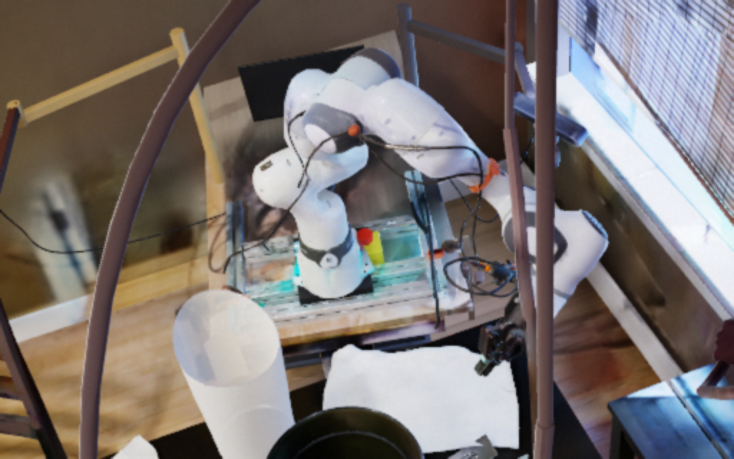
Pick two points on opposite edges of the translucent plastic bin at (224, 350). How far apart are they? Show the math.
Real size ≈ 18.9 cm
Edge pixels: (192, 393), (282, 353)
Apparent size = √((282 − 192)² + (393 − 353)²) = 98 px
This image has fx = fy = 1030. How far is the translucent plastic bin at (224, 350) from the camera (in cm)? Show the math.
Distance from the camera = focal length × real size ÷ apparent size = 1030 × 18.9 ÷ 98 = 198.6 cm
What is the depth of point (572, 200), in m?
3.429
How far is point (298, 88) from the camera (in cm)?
187.8
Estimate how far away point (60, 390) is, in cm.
327.1
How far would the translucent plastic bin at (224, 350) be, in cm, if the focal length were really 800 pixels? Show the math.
Distance from the camera = focal length × real size ÷ apparent size = 800 × 18.9 ÷ 98 = 154.3 cm
